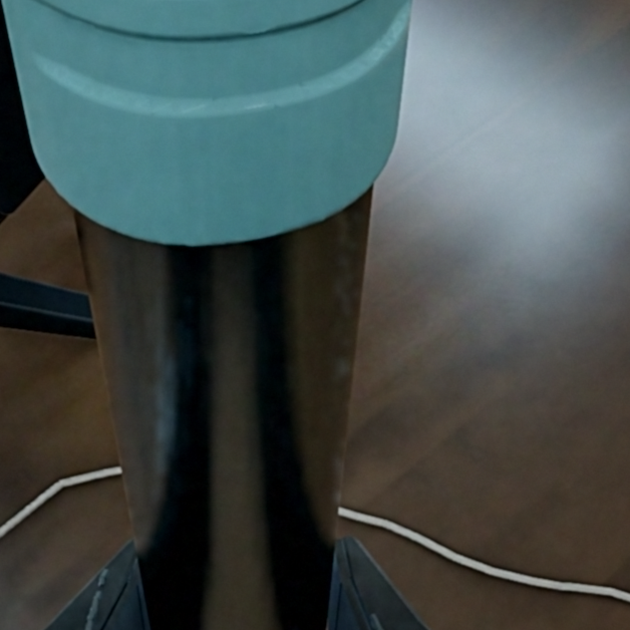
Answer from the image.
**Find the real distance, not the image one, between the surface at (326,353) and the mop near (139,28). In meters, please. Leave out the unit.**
0.035

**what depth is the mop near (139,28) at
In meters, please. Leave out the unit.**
0.059

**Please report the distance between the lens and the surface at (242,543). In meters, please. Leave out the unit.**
0.106

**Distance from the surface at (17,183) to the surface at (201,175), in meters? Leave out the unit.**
0.691

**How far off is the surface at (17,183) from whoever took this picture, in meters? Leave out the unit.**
0.730

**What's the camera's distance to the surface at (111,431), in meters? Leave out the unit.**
1.187

